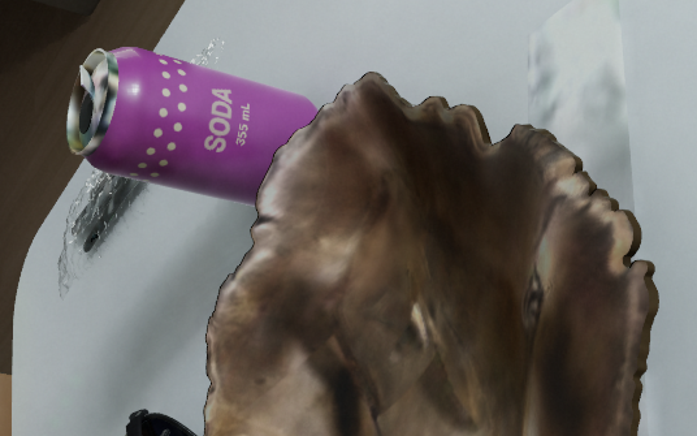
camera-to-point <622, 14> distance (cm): 53.5
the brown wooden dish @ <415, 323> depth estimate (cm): 59.8
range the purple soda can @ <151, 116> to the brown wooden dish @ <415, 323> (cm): 17.5
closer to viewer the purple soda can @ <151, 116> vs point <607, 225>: point <607, 225>
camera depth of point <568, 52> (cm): 55.8
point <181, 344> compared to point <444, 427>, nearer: point <444, 427>
